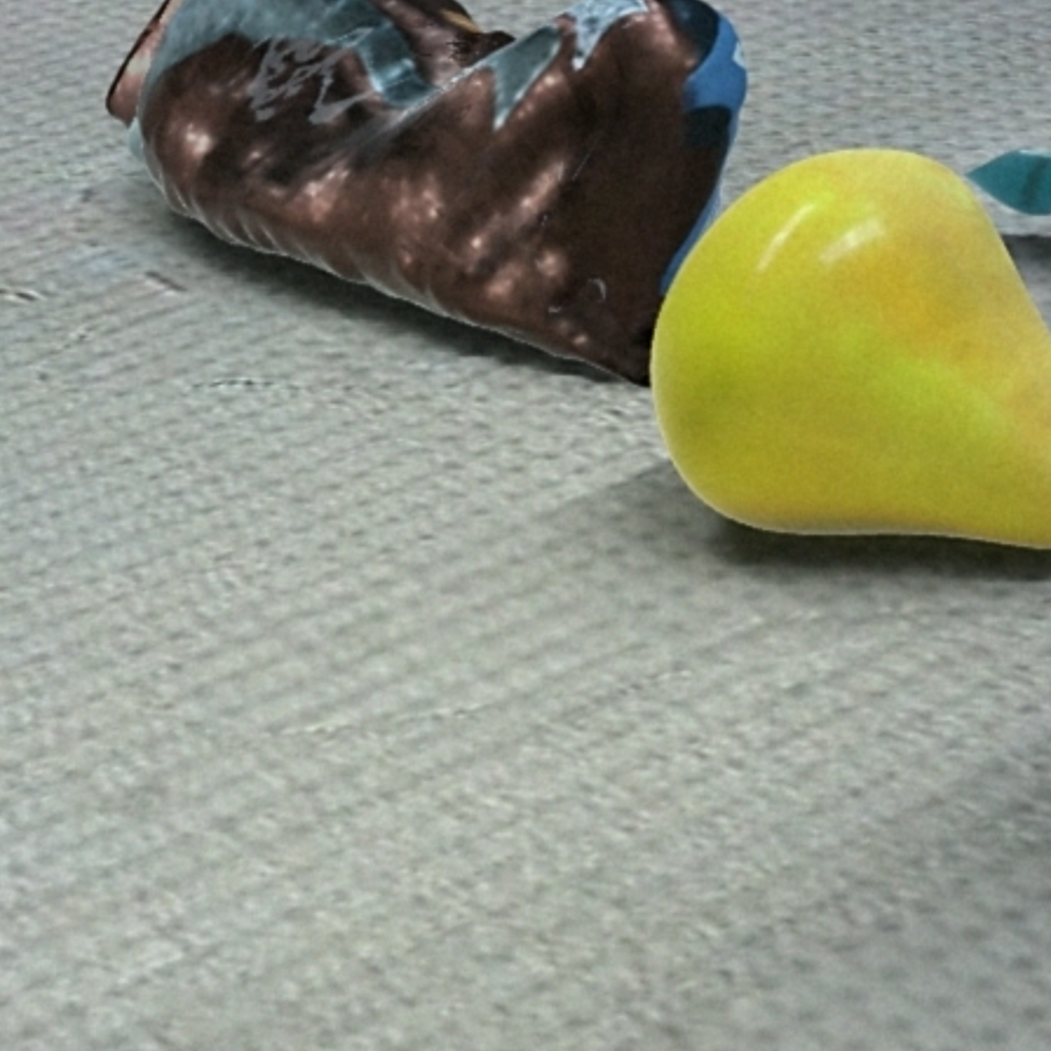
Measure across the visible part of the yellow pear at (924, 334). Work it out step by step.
Physical size ≈ 6.8 cm
Endpoints: (902, 534), (943, 166)
Apparent size = √((943 - 902)² + (534 - 166)²) = 370 px
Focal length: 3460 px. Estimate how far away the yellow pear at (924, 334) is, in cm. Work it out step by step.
Depth = focal length · physical size / apparent size = 3460 · 6.8 / 370 = 63.6 cm
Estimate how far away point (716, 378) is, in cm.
62.8
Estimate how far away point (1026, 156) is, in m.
0.755
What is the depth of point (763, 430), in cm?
62.8
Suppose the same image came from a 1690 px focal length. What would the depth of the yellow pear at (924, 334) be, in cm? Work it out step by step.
Depth = focal length · physical size / apparent size = 1690 · 6.8 / 370 = 31.1 cm
